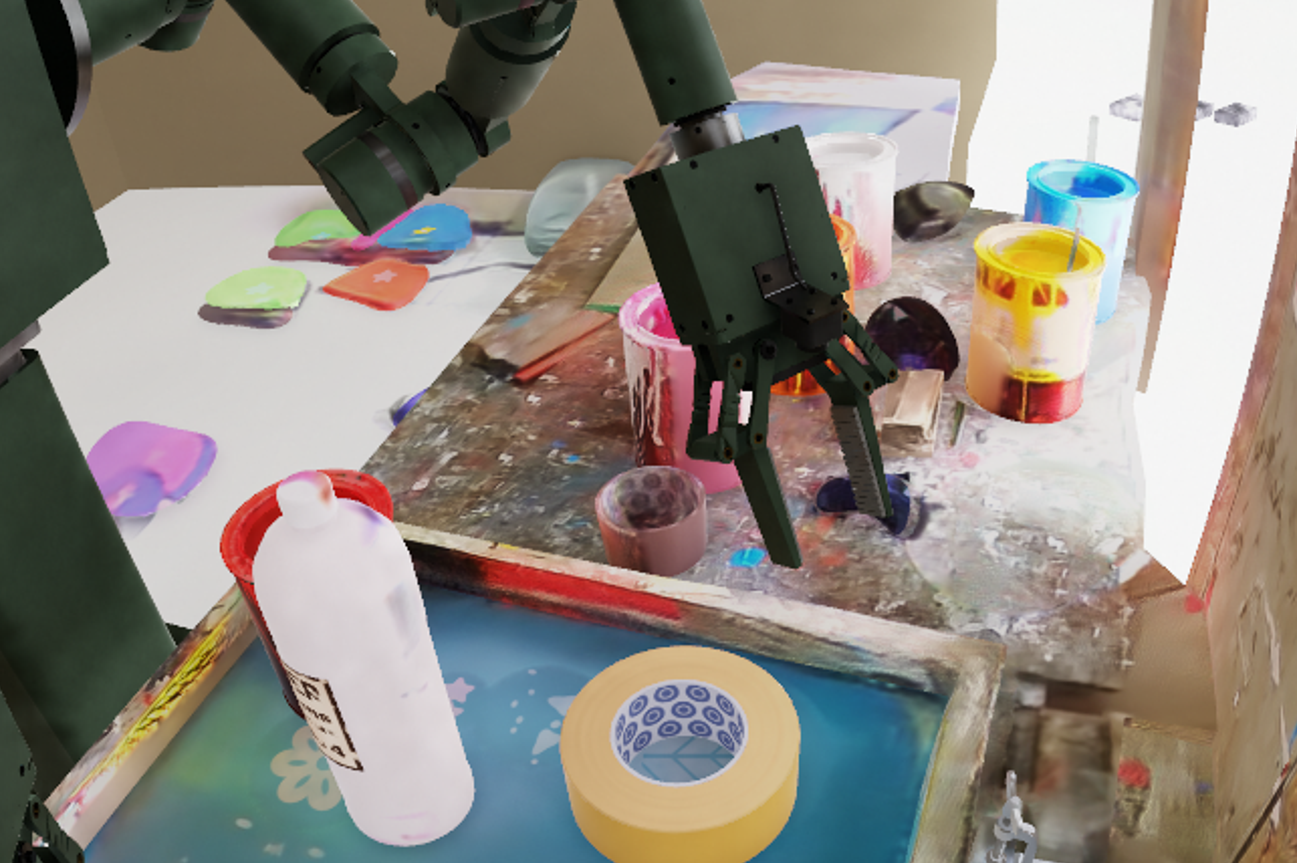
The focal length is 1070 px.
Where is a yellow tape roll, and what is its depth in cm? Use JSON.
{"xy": [759, 732], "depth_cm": 60.0}
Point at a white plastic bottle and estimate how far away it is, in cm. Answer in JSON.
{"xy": [358, 690], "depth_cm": 53.9}
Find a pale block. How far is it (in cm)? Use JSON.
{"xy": [914, 420], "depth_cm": 84.9}
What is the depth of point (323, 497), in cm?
49.5
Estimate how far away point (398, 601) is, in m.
0.52
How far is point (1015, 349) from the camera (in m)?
0.83
